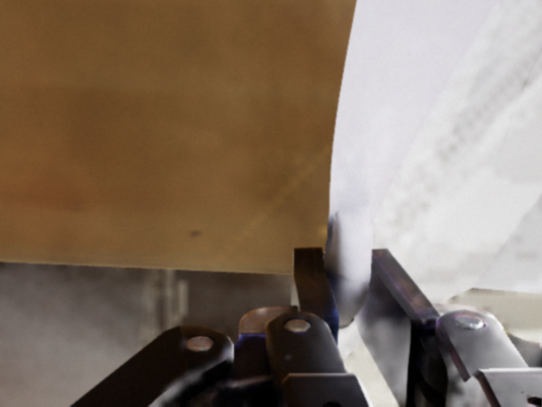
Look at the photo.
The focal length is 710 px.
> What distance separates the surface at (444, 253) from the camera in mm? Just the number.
259
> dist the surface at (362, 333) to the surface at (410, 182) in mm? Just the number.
44
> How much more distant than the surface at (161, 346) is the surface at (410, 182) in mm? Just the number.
70
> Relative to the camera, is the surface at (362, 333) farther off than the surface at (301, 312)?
Yes
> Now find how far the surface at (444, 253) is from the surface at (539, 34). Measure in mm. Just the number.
110
